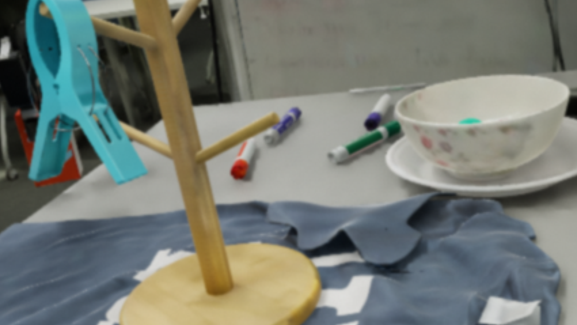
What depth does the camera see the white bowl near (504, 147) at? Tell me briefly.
About 25.5 inches from the camera.
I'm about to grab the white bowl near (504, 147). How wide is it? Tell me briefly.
Best guess: 6.1 inches.
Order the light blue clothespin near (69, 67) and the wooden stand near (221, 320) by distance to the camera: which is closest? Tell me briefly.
I'd say the light blue clothespin.
